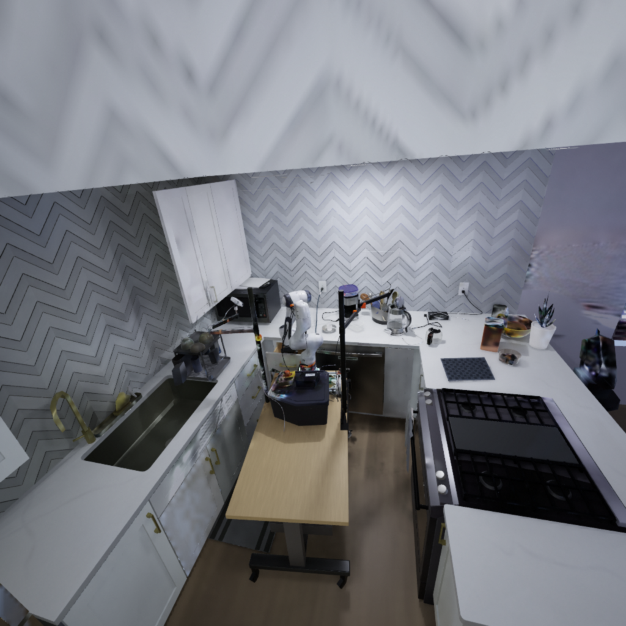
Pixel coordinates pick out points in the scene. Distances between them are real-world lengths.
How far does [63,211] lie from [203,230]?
0.87 m

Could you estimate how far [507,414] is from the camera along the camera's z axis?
5.754ft

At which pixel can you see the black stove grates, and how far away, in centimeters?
(592, 513), 121.8 centimeters

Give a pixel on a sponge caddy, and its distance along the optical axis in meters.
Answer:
(107, 423), 1.926 meters

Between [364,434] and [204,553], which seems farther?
[364,434]

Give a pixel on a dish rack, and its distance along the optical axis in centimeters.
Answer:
[208, 373], 230.3 centimeters

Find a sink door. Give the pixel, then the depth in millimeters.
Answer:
(184, 526), 1785 millimeters

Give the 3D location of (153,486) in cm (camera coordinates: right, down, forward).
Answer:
(-78.8, 86.0, 151.6)

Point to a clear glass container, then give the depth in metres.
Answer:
(398,313), 2.522 metres

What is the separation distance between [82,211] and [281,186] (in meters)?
1.55

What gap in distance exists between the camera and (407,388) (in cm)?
266.7

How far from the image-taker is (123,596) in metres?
1.39

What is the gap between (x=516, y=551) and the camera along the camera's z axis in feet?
3.79

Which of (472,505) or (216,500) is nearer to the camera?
(472,505)

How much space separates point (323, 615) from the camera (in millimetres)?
1725

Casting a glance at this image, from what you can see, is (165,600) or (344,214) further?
(344,214)

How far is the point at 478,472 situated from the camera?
4.624 ft

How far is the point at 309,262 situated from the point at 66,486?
2.36 meters

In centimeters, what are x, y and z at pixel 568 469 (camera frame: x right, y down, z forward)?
(115.8, 71.1, 139.0)

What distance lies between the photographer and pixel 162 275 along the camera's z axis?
240.3 centimetres

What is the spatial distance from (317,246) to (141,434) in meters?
2.09

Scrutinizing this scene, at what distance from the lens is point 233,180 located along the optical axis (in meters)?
2.77
